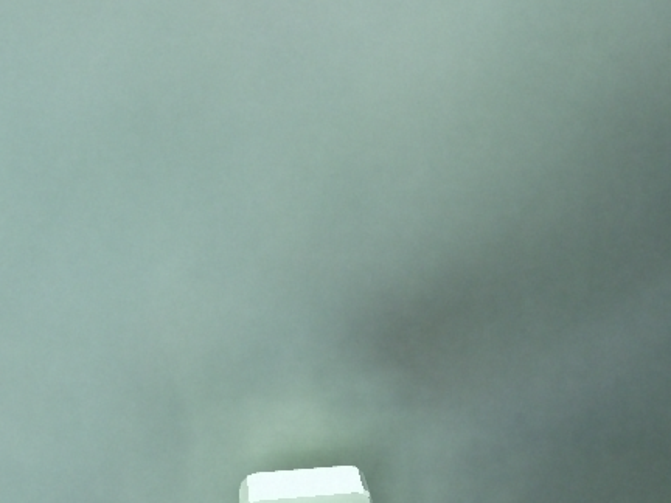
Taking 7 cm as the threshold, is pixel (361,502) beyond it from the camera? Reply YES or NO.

YES

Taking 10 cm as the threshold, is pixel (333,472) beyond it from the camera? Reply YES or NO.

YES

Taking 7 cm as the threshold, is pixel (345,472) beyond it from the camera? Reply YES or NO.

YES

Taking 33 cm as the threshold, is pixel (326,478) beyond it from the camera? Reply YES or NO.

NO

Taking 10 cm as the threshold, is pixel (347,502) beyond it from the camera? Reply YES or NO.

YES

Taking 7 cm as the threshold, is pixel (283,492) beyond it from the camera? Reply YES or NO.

YES

